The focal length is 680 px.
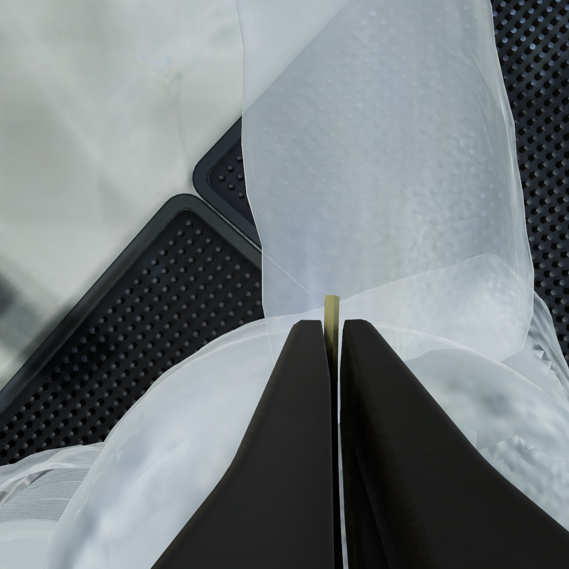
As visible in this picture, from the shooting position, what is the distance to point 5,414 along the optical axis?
13.07 inches

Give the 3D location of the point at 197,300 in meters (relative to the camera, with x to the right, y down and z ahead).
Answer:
(-0.043, 0.008, 0.332)

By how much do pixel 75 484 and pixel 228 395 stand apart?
0.210 m

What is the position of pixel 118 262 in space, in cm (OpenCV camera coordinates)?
(-8.0, -1.0, 32.6)

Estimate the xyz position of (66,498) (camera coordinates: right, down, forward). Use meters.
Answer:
(-0.084, 0.083, 0.262)

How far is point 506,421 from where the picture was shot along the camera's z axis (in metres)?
0.095

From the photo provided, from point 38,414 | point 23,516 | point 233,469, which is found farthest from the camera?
point 38,414

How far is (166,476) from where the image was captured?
92 millimetres

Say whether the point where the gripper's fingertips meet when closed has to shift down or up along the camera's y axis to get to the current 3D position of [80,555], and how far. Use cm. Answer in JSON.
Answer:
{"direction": "down", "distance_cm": 2.8}

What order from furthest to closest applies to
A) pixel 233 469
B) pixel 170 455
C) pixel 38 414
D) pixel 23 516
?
pixel 38 414, pixel 23 516, pixel 170 455, pixel 233 469

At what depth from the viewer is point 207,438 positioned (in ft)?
0.303

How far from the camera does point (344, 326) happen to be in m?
0.083

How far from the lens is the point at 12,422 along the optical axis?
331 millimetres

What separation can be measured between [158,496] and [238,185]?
0.835 feet

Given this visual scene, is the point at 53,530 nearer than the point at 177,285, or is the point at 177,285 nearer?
the point at 53,530

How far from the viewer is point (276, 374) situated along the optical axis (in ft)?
0.220

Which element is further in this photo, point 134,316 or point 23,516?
point 134,316

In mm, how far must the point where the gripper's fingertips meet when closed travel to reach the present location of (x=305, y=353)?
16

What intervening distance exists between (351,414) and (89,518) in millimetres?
46

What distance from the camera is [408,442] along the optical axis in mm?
54

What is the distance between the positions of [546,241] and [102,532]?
0.290 metres

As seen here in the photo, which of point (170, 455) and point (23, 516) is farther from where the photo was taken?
point (23, 516)

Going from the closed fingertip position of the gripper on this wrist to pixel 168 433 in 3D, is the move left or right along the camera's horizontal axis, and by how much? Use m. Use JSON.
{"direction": "left", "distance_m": 0.022}

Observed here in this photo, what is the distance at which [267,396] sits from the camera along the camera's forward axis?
0.062 meters

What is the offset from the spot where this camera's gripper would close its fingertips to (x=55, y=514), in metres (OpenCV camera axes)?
(-0.088, 0.073, 0.158)
